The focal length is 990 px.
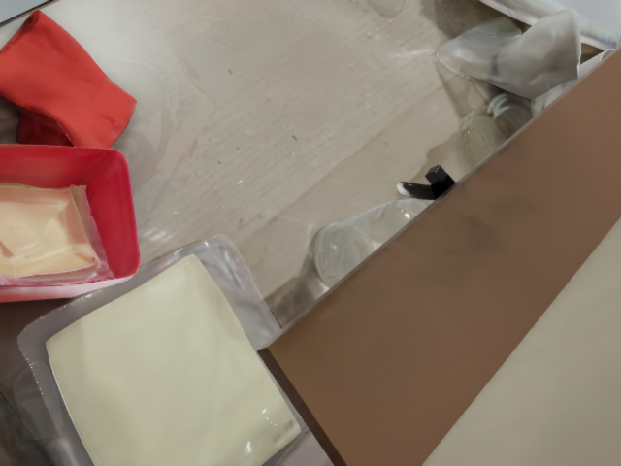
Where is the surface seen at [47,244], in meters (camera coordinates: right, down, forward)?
(-0.232, 0.010, 0.874)

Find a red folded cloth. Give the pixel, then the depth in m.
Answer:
(43, 89), 0.925 m

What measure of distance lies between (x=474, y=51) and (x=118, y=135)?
593 mm

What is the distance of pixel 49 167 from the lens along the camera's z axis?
86.1cm

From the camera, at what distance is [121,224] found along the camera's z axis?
2.841ft

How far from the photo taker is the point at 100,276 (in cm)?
85.3

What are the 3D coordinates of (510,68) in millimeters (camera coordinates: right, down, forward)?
(273, -224, 1344)

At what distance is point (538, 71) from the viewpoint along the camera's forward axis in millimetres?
1318

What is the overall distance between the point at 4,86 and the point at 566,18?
2.388 feet

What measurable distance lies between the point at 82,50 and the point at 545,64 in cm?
63.0

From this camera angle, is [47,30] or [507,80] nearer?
[47,30]

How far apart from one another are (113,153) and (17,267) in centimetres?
12.6

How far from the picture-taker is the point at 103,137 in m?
0.947

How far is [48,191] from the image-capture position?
872 mm

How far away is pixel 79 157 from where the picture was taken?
85.7 centimetres

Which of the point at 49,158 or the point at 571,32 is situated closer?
the point at 49,158

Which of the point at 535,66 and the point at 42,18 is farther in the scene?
the point at 535,66

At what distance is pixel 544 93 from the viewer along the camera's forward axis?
4.589ft
